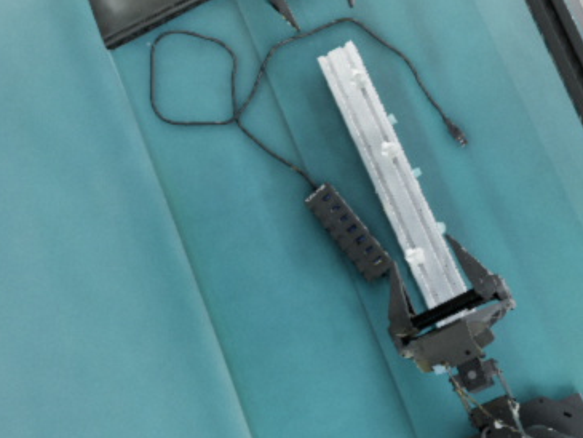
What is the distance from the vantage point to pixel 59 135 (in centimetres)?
161.7

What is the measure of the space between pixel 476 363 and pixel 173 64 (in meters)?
0.812

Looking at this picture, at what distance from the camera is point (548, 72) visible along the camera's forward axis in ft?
5.672

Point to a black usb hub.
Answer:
(342,232)

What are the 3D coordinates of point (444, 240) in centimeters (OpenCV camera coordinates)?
(22.8, 3.2, 172.5)

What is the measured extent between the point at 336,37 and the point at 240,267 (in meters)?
0.389

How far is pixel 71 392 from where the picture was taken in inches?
51.00

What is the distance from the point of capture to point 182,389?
1629 mm

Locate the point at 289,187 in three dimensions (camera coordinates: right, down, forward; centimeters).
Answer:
(-0.2, -4.8, 181.2)

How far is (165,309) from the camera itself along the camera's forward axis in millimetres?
1704

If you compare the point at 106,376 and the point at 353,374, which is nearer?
the point at 106,376

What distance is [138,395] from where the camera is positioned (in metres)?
1.470

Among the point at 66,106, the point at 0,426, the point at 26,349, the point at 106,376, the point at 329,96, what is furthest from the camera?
the point at 329,96

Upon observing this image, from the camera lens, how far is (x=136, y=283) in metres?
1.642

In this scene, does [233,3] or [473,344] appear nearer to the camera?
[473,344]

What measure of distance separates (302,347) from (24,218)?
0.533m

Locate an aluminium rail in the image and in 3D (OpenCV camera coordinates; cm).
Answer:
[440, 283], at (21.6, 9.4, 168.5)

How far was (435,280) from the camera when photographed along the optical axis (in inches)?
66.44

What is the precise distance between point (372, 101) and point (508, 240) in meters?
0.294
